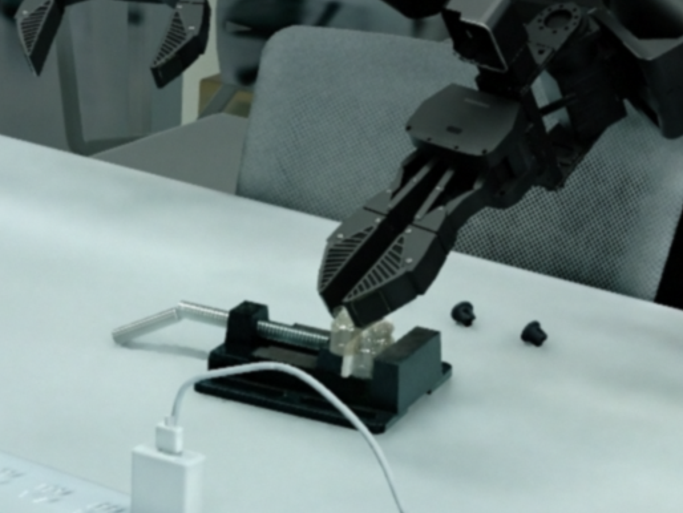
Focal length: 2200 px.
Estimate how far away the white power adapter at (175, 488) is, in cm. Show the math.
Real size ≈ 4.5 cm
Edge pixels: (131, 487), (204, 489)
Apparent size = sqrt((204 - 131)^2 + (489 - 487)^2) = 73 px
Depth = focal length * real size / apparent size = 2200 * 4.5 / 73 = 135.6 cm
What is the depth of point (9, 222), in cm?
189.9
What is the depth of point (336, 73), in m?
2.010
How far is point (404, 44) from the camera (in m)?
2.003
